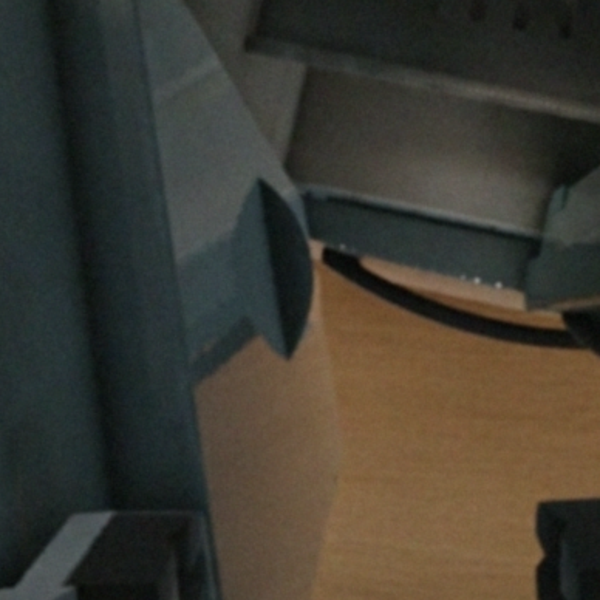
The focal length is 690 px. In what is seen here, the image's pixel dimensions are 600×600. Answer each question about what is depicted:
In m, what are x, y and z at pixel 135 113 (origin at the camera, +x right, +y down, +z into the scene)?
(-0.027, -0.031, 0.116)

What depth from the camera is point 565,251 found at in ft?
1.164

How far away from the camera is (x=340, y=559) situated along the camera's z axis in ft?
2.131

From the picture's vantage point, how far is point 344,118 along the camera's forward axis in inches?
17.48

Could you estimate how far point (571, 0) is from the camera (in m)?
0.431

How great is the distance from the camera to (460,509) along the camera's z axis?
640 mm

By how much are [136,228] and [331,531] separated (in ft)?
1.909

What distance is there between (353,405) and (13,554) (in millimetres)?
577

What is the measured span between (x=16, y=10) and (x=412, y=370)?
0.574 metres

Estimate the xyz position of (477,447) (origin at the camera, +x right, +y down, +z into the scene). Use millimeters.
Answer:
(165, 134, 640)

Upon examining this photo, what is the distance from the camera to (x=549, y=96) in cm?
26.9

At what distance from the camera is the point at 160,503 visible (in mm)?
114

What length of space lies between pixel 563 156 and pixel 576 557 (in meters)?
0.402

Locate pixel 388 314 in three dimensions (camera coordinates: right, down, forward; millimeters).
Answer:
(86, 12, 653)

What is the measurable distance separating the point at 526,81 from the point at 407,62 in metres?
0.050

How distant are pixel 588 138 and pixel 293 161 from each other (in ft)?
0.633

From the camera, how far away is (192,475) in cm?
11.4

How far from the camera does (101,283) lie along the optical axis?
116mm
